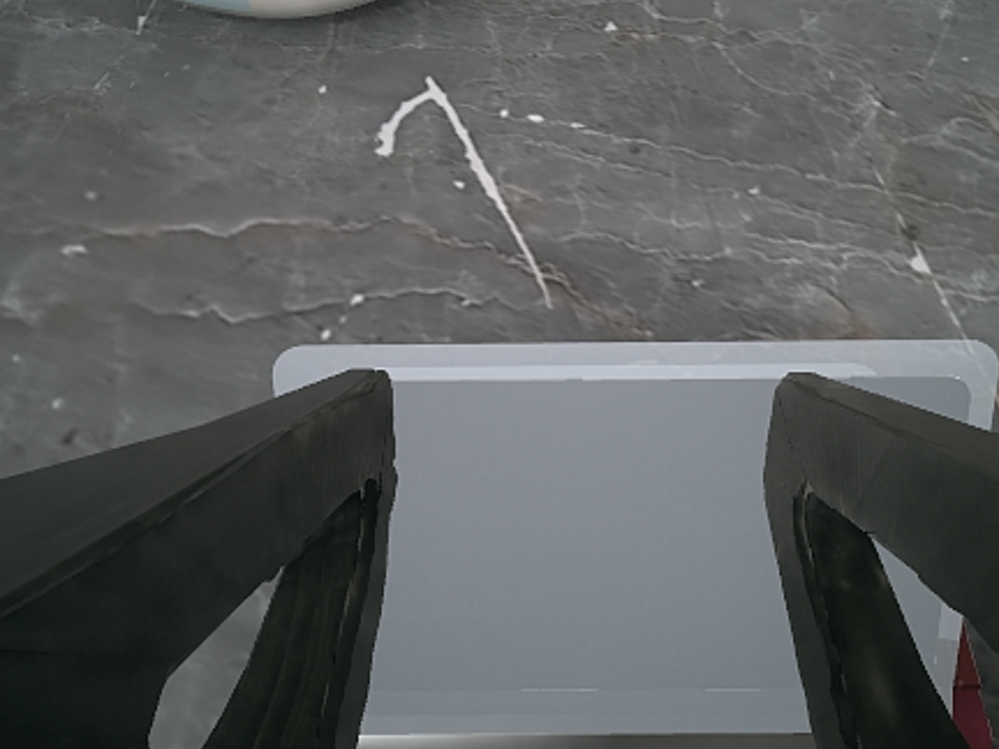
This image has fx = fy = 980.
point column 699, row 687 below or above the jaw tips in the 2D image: Below
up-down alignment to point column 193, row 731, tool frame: 2.8 inches down
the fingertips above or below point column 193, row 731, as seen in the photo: Above
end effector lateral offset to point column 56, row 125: 4.7 inches left
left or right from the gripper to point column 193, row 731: Left
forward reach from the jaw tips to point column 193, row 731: 0.8 inches
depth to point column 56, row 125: 8.9 inches
